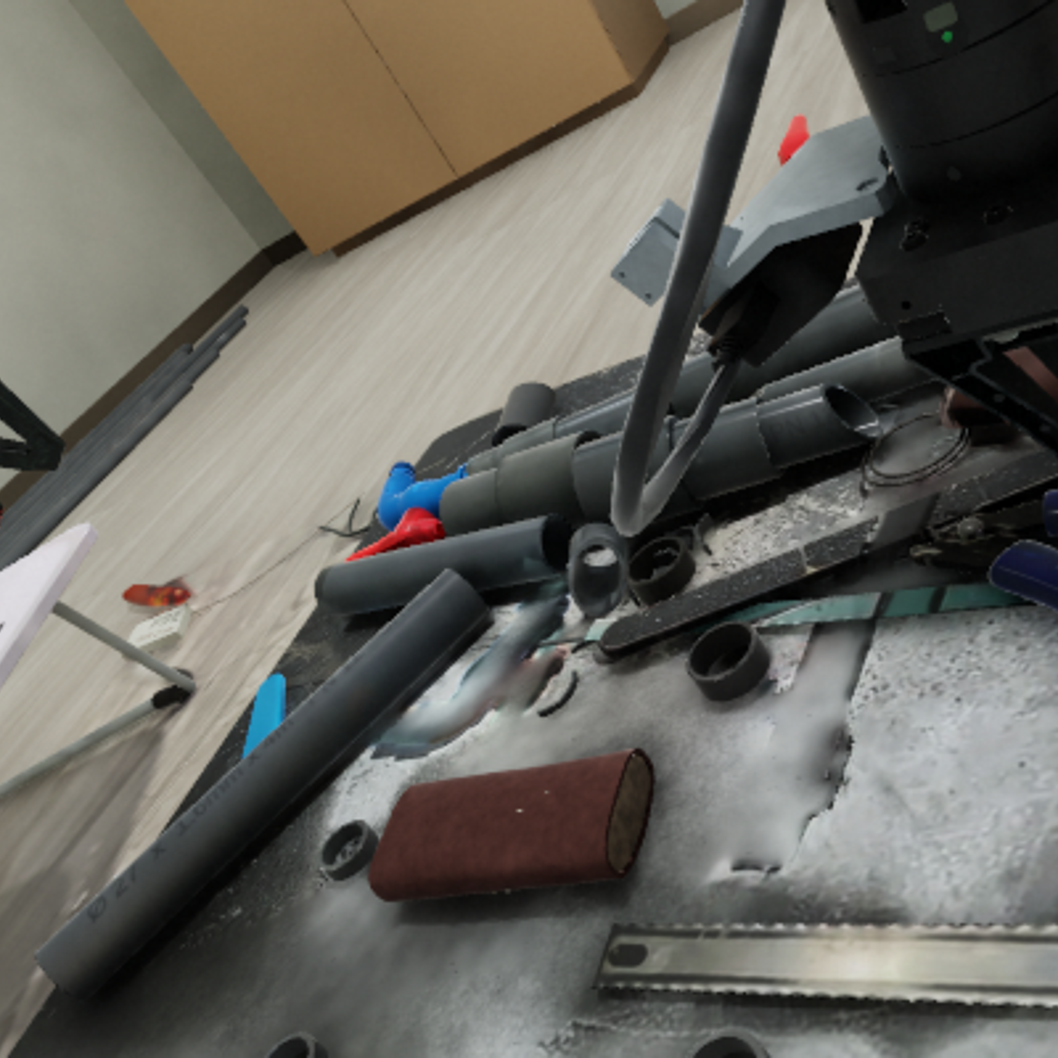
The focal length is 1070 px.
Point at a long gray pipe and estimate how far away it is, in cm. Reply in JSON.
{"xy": [122, 924], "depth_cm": 40.5}
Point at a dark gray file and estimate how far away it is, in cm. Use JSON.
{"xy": [818, 562], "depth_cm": 37.0}
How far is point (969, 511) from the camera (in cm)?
35.0
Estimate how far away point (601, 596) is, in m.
0.43
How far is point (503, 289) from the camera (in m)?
1.93
